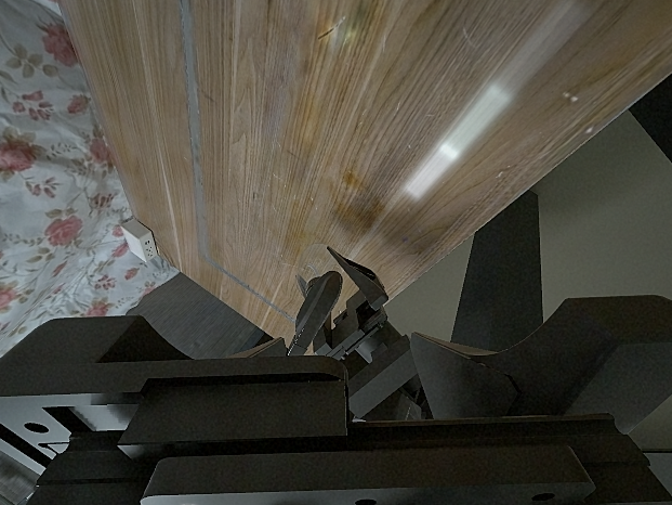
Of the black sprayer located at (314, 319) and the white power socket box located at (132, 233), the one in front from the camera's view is the black sprayer.
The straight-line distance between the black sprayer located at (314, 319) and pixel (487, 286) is 24.3 inches.
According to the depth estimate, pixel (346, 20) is 11.0 inches from the camera.
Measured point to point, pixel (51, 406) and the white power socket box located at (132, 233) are 38.4 inches apart.
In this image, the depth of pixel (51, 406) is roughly 1.7 inches.
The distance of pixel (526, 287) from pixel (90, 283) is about 50.3 inches.
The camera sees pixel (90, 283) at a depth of 33.8 inches.
